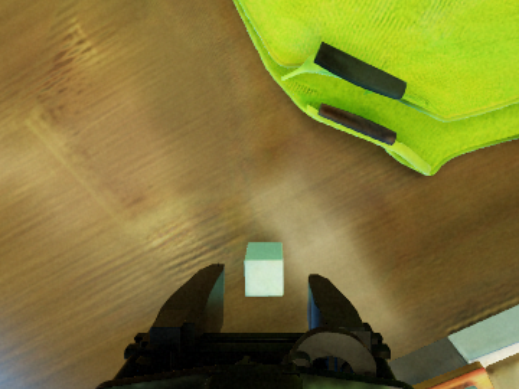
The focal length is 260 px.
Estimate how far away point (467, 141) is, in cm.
16.5
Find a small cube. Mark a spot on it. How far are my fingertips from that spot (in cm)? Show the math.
Where the fingertips would meet: at (265, 296), depth ≈ 14.3 cm
Small cube: at (268, 270), depth ≈ 15.6 cm
Ahead = object depth − fingertip depth = 15.6 − 14.3 = 1.3 cm
Right of the fingertips ≈ 0.2 cm
Down from the fingertips ≈ -0.9 cm
Distance = √(ahead² + right² + down²) = √(1.3² + 0.2² + (-0.9)²) = 1.6 cm
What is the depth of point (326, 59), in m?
0.123
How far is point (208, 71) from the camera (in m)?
0.162
